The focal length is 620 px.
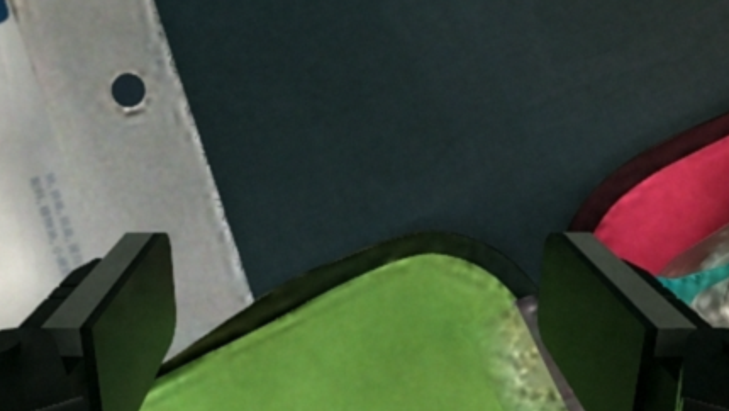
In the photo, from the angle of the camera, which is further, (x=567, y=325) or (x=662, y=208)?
(x=662, y=208)

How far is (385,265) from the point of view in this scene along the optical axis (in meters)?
0.19

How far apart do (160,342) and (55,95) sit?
110 millimetres

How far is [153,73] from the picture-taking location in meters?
0.18

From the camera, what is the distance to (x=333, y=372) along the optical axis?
19.4 cm

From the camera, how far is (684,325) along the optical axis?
0.268 feet

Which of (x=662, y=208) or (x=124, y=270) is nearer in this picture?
(x=124, y=270)

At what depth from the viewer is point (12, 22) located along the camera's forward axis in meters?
0.18

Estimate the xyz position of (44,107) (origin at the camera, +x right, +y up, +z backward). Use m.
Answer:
(-0.097, 0.030, -0.182)

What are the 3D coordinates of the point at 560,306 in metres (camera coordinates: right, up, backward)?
(0.034, -0.017, -0.110)

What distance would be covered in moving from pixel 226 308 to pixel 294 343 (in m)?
0.02

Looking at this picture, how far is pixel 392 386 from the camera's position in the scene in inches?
7.68

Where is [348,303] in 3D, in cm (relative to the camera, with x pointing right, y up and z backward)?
(-0.5, -3.0, -19.2)

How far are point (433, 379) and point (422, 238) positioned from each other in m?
0.04

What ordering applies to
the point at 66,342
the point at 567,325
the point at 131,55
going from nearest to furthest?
the point at 66,342
the point at 567,325
the point at 131,55

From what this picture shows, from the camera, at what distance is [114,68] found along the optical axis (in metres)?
0.18

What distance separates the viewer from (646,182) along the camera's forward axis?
192 millimetres

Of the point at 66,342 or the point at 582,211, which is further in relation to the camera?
the point at 582,211

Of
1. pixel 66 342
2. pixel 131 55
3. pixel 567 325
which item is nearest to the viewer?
pixel 66 342

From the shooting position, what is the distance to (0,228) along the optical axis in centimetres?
17.4

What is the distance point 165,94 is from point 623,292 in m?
0.14

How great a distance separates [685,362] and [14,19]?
192 mm
